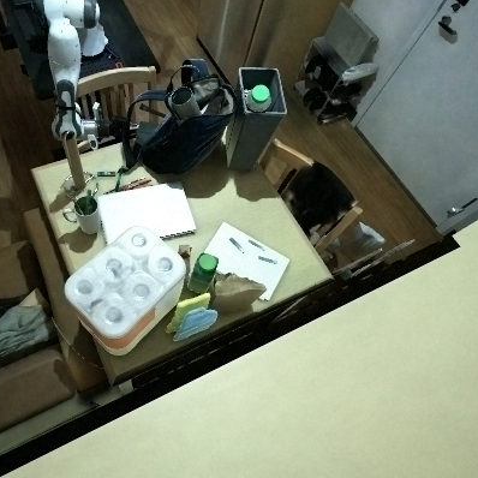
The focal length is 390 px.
Distance from the navy blue backpack located at <184, 149> to the blue packet located at <201, 316>? I need it in cm. Digits only.
=> 63
Out of the grey shirt and the blue packet located at <201, 316>, which one is the farther away?
=> grey shirt
What would you say the width of the navy blue backpack located at <184, 149> is? I need it in cm. Digits only.
=> 34
